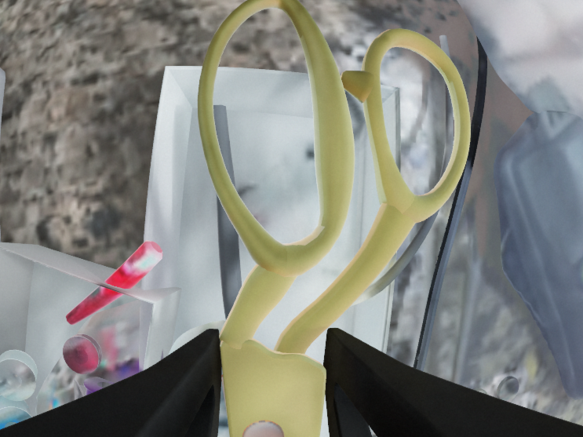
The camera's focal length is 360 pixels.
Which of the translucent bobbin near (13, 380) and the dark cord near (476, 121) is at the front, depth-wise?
The translucent bobbin.
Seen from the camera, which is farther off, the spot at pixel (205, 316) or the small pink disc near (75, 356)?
The spot at pixel (205, 316).
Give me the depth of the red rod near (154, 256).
Approx. 4 inches.
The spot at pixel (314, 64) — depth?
Approx. 3 inches.
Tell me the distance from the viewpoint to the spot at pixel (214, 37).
Approx. 3 inches.
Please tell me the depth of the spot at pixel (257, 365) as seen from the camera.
Approx. 3 inches.
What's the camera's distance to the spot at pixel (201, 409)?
Approx. 3 inches.
